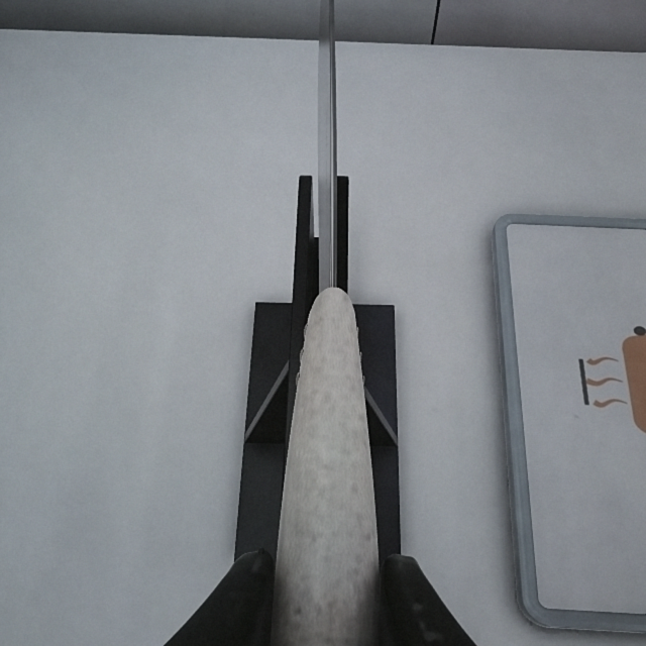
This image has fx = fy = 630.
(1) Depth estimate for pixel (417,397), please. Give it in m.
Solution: 0.34
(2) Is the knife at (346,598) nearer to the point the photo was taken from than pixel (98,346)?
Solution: yes
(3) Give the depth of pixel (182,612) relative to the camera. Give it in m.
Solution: 0.29
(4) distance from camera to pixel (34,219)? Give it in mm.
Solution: 390
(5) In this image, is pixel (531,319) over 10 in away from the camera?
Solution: yes
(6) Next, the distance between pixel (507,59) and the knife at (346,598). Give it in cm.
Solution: 44
